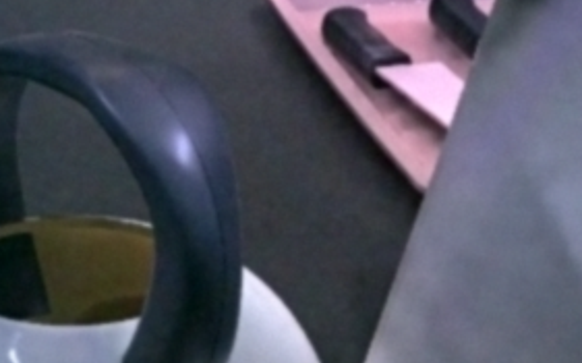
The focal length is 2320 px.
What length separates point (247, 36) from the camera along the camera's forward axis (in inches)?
33.25

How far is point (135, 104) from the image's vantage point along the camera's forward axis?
45.3 centimetres

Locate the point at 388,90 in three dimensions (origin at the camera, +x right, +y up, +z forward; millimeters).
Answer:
(33, 31, 793)

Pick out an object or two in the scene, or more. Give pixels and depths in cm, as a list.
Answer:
- toy kitchen knife [438, 92]: 76.7 cm

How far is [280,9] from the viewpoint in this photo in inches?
32.85

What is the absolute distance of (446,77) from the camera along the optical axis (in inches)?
30.70

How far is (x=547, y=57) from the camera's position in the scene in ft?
1.787

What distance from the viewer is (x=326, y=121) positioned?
0.771 meters

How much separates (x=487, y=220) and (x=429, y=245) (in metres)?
0.015

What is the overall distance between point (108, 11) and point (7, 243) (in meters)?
0.345

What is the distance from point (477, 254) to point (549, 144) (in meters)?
0.031

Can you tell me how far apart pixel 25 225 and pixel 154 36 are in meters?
0.328

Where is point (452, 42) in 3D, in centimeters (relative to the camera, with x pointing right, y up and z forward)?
(5.8, 5.0, 83.0)

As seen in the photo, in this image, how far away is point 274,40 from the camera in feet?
2.762

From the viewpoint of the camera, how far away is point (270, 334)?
0.493 meters
